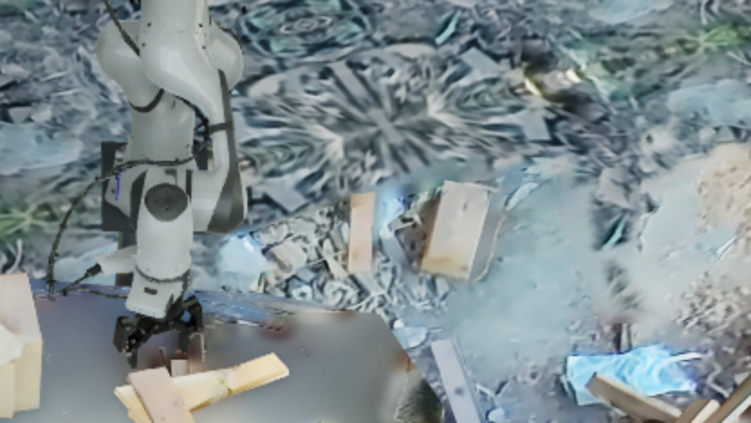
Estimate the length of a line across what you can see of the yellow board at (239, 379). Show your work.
True size ≈ 20.0 cm
Edges: (180, 395), (287, 368)
Size in the image = √((287 - 180)² + (395 - 368)²) = 110 px
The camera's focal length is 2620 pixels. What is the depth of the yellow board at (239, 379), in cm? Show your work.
Depth = focal length · true size / size in the image = 2620 · 20.0 / 110 = 476.4 cm
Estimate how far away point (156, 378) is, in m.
4.466
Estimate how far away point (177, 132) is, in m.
4.628
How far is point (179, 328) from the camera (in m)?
4.261
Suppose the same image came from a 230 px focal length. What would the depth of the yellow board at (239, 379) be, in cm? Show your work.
Depth = focal length · true size / size in the image = 230 · 20.0 / 110 = 41.8 cm
